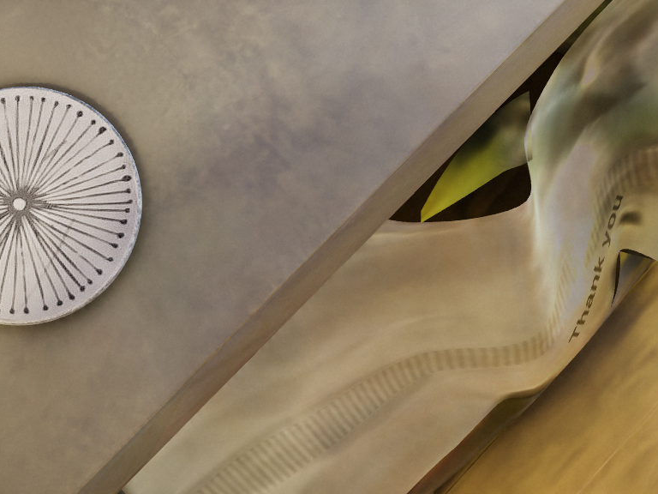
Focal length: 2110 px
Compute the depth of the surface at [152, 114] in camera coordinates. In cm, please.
92 centimeters

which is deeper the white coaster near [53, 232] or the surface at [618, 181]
the surface at [618, 181]

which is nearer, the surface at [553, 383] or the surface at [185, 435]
the surface at [185, 435]

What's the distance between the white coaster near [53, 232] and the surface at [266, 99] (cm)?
11 centimeters

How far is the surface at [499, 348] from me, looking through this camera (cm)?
144 centimeters

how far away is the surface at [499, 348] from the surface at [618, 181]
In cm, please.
16 centimeters

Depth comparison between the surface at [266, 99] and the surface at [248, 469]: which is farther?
the surface at [248, 469]

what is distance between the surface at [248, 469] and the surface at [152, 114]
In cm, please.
58 centimeters

